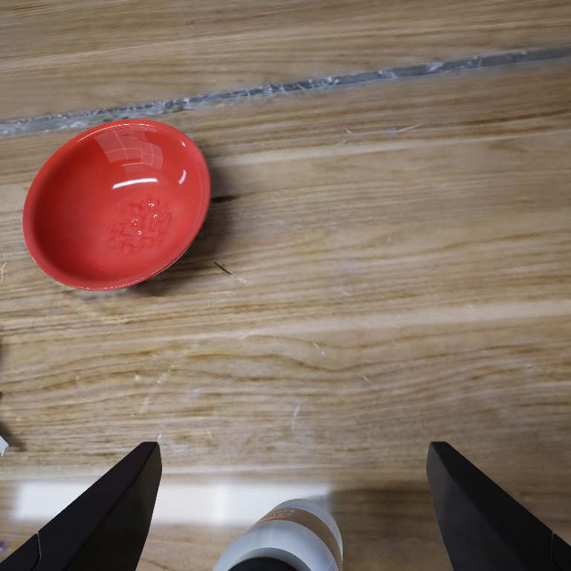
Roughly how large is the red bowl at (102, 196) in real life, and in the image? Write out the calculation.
Actual size ≈ 16.6 cm
Opposite edges: (27, 249), (205, 160)
Size in pixels = √((205 - 27)² + (249 - 160)²) = 199 px
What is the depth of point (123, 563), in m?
0.10
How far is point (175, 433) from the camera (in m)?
0.36
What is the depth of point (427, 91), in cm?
44.9
